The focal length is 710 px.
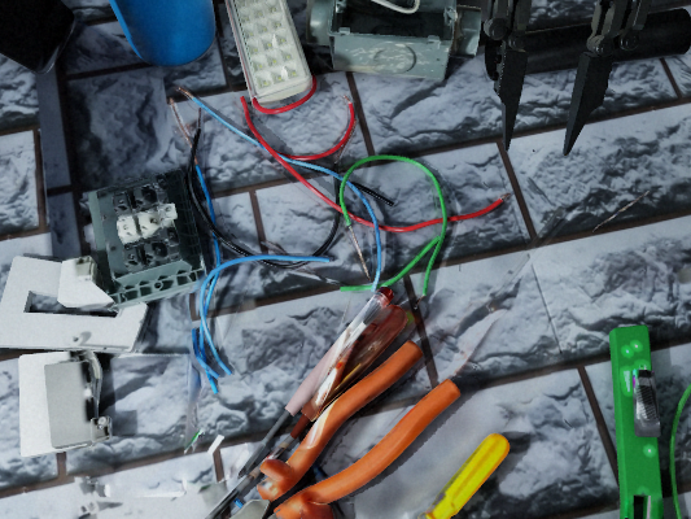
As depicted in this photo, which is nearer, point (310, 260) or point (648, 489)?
point (648, 489)

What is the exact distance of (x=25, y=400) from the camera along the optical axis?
474 mm

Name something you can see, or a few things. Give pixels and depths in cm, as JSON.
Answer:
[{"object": "white led emergency lamp", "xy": [276, 57], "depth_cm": 56.4}, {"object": "white frame plate", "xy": [109, 335], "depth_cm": 49.1}, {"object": "orange handled pliers", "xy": [333, 417], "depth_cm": 46.4}, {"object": "dark red screwdriver", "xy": [393, 325], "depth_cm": 48.3}, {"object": "pink handled screwdriver", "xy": [307, 391], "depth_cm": 47.4}]

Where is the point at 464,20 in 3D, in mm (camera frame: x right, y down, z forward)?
(92, -184, 551)

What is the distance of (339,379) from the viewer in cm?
47.3

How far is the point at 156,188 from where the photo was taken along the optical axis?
509 millimetres

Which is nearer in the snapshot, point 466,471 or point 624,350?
point 466,471

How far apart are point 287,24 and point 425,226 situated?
0.20 meters

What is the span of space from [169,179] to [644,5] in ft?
1.10

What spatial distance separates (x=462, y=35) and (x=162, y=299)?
0.30 metres

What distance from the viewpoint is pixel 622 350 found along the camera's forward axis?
19.13 inches

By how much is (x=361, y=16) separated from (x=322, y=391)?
0.32m

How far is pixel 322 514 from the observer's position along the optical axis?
0.44 metres

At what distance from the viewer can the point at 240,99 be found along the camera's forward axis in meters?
0.57

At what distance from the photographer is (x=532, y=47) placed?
1.817ft

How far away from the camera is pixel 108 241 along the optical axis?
508 mm

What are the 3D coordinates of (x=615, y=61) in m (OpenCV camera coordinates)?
(0.214, -0.157, 0.571)
